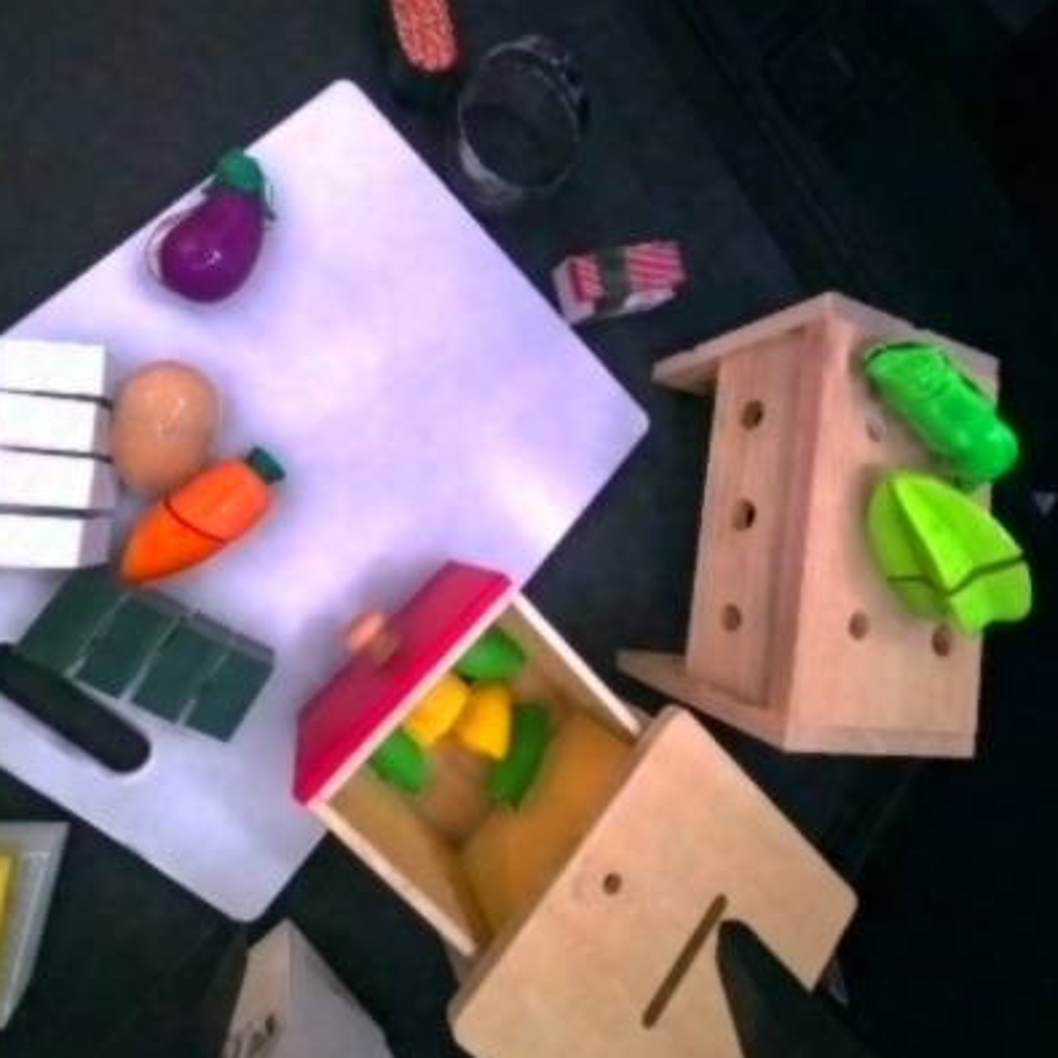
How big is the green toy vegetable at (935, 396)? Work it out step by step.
Physical size ≈ 7.6 cm
Endpoints: (897, 348), (999, 476)
Apparent size = √((999 − 897)² + (476 − 348)²) = 164 px
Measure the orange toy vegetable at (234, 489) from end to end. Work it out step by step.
Physical size ≈ 4.5 cm
Endpoints: (197, 527), (268, 455)
Apparent size = √((268 − 197)² + (527 − 455)²) = 101 px
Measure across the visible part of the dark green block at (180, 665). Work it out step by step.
Physical size ≈ 2.3 cm
Endpoints: (161, 652), (206, 682)
Apparent size = √((206 − 161)² + (682 − 652)²) = 54 px
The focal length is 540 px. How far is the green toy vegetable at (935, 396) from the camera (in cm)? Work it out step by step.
Depth = focal length × physical size / apparent size = 540 × 7.6 / 164 = 25.0 cm
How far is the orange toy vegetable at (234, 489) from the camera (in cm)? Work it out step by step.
Depth = focal length × physical size / apparent size = 540 × 4.5 / 101 = 24.1 cm
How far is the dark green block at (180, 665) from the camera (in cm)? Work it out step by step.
Depth = focal length × physical size / apparent size = 540 × 2.3 / 54 = 23.0 cm
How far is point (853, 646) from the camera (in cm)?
24.6
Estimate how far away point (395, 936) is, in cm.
29.9
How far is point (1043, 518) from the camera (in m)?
0.485
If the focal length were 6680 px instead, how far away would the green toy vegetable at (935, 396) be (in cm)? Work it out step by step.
Depth = focal length × physical size / apparent size = 6680 × 7.6 / 164 = 309.6 cm
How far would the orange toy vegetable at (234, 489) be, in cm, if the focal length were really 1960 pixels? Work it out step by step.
Depth = focal length × physical size / apparent size = 1960 × 4.5 / 101 = 87.3 cm
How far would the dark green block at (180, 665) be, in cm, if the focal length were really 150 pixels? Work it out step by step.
Depth = focal length × physical size / apparent size = 150 × 2.3 / 54 = 6.4 cm
